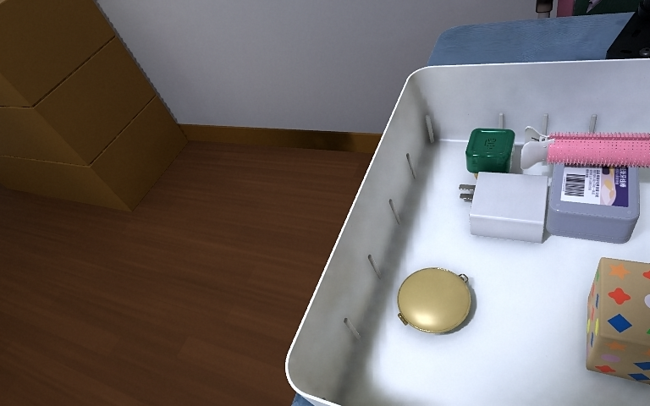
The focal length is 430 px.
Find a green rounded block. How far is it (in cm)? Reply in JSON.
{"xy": [489, 154], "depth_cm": 38.6}
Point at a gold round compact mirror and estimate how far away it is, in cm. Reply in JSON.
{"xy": [426, 299], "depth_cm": 33.6}
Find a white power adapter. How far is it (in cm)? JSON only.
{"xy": [519, 210], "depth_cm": 35.3}
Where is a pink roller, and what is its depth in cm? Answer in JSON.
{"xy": [587, 148], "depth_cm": 34.0}
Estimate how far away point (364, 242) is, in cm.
34.9
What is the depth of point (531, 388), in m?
0.293
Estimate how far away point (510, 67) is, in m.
0.387
